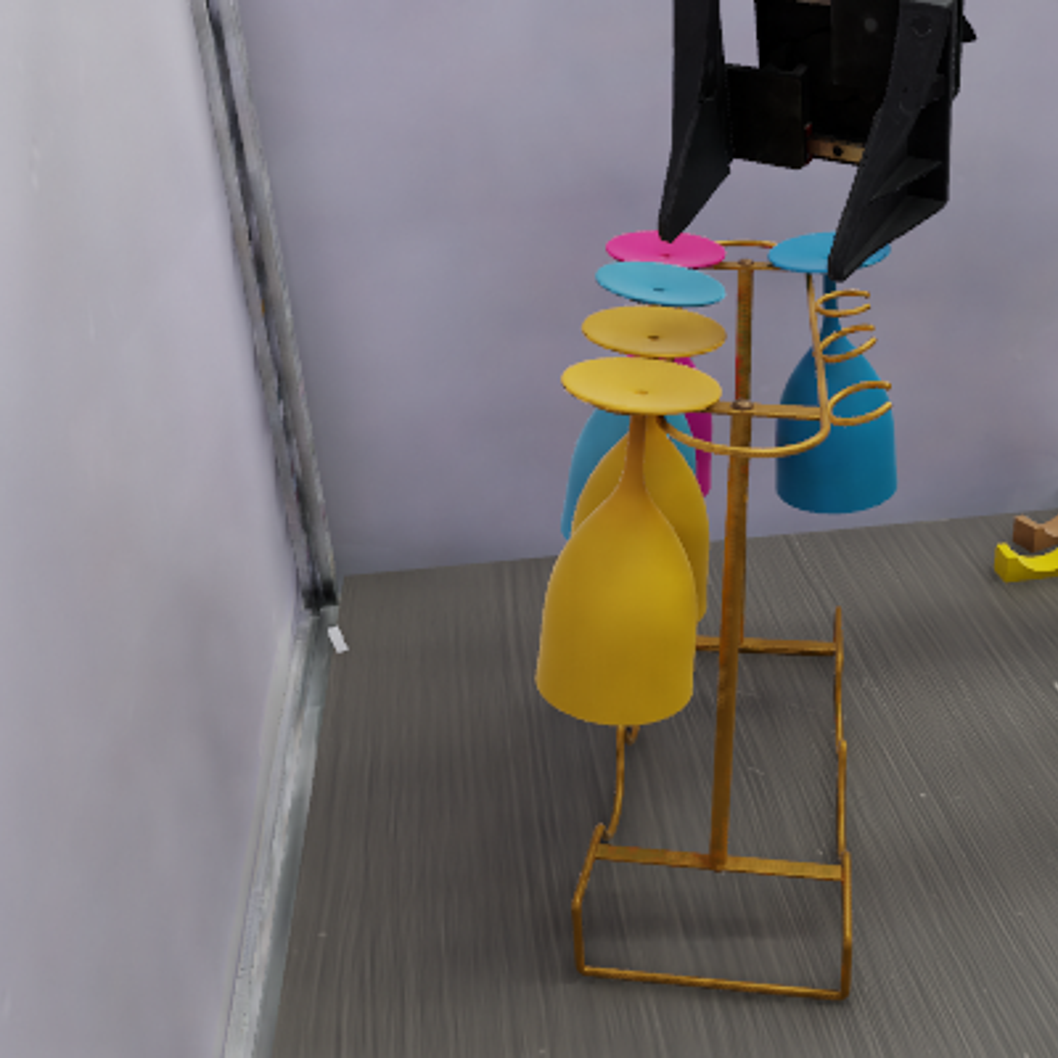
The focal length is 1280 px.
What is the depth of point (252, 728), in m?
0.904
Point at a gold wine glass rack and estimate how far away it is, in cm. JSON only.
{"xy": [842, 871], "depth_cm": 73.3}
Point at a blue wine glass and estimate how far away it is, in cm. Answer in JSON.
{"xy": [694, 286], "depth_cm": 74.9}
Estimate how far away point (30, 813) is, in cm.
47.8
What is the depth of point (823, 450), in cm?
82.8
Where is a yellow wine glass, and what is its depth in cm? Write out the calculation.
Pixel: (636, 591)
Endpoints: (611, 724), (643, 357)
Span in pixels = √((643 − 611)² + (724 − 357)²) = 368 px
Physical span ≈ 18.2 cm
Depth = focal length × physical span / span in pixels = 1280 × 18.2 / 368 = 63.3 cm
